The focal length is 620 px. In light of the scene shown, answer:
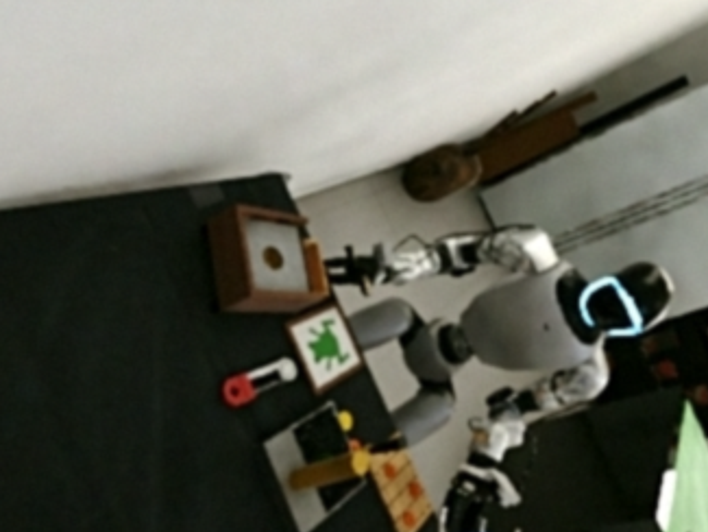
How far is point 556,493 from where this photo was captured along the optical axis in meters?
2.05

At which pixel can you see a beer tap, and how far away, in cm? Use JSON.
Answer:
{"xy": [288, 478], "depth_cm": 95.2}

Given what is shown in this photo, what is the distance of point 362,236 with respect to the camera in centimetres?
259.0

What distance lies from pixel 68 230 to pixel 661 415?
79.61 inches

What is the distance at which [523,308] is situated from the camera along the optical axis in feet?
3.90

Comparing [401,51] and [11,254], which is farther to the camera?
[401,51]

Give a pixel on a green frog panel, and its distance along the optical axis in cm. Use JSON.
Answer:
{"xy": [319, 343], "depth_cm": 111.7}

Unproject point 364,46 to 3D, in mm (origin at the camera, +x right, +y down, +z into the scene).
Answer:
(21, -302, 861)

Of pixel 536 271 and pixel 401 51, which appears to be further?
pixel 536 271

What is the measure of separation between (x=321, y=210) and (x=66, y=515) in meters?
1.77

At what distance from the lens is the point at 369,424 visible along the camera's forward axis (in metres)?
1.15

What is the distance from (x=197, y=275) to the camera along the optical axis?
3.267 feet

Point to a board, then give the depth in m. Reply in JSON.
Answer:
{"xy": [395, 493], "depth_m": 1.121}

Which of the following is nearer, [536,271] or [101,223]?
[101,223]

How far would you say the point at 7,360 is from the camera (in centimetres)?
78.1

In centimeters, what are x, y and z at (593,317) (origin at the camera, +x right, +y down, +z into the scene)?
(44.2, 9.4, 108.5)

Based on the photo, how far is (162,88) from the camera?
0.71 meters

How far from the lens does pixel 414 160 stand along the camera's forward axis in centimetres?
288.2

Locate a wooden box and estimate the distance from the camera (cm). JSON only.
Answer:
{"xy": [271, 291], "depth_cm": 96.5}

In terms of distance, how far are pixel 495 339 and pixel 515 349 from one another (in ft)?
0.17

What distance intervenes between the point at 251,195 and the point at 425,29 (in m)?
0.42
